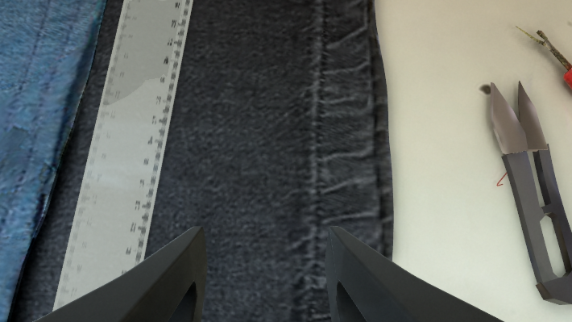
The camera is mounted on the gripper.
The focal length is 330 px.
Q1. Find how much the red seam ripper is above or below the end effector axis, per the wrist camera.
(1) down by 3 cm
(2) up by 3 cm
A1. (2) up by 3 cm

Q2. How far sideways must you move the gripper to be aligned with the red seam ripper?
(1) right by 15 cm
(2) left by 15 cm
A2. (1) right by 15 cm

Q3. How far in the gripper's pointing direction does the red seam ripper lie beyond the fingertips?
(1) 19 cm
(2) 10 cm
(3) 36 cm
A3. (2) 10 cm

